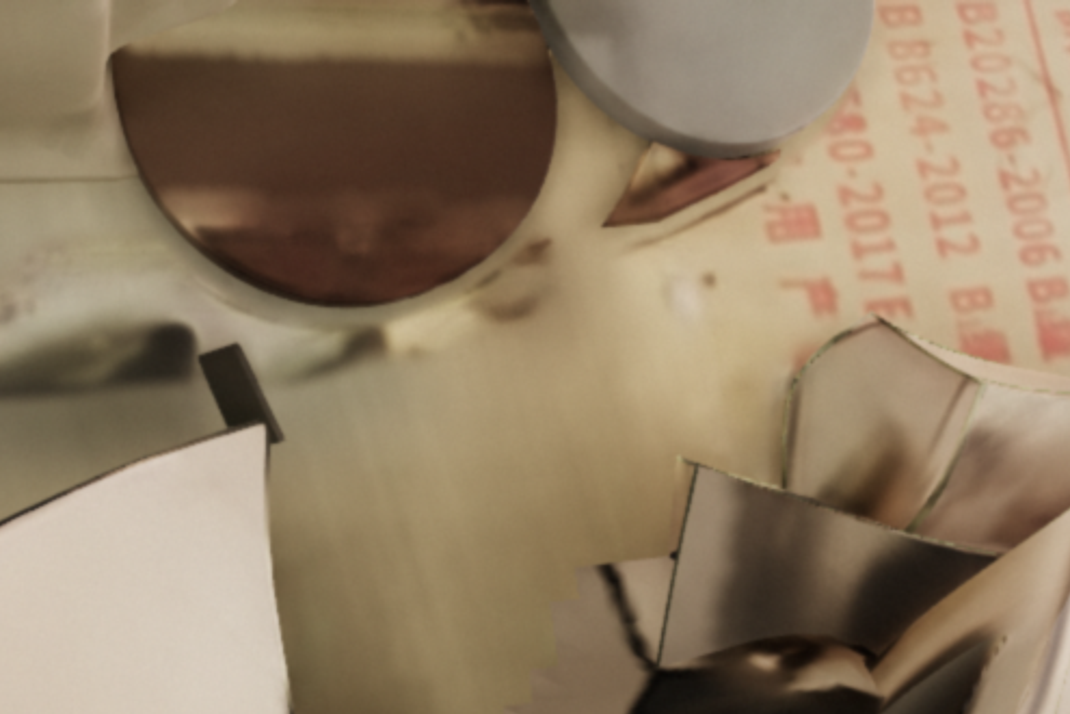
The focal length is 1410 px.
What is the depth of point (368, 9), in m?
0.64
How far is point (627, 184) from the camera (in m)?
0.67
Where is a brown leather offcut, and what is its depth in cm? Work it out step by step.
Position in the image: (671, 193)
Edge pixels: (670, 147), (697, 202)
Apparent size = √((697 − 670)² + (202 − 147)²) = 61 px
True size ≈ 3.0 cm
Depth = focal length × true size / apparent size = 1410 × 3.0 / 61 = 69.3 cm
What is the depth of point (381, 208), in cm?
62.5
